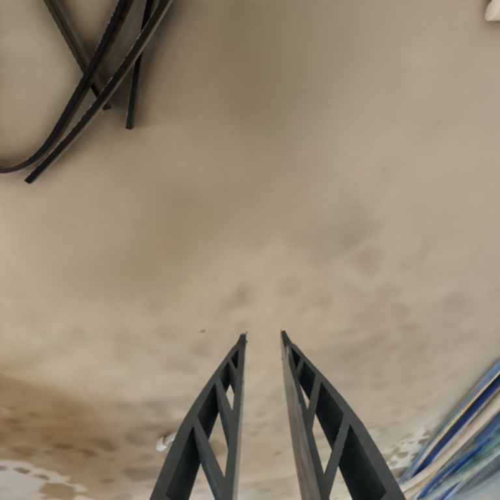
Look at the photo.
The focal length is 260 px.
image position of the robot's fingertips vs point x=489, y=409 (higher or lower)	higher
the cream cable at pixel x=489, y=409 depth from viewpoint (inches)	9.2
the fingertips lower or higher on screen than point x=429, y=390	higher
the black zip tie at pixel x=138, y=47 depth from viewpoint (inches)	3.2
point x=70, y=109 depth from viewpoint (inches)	3.5
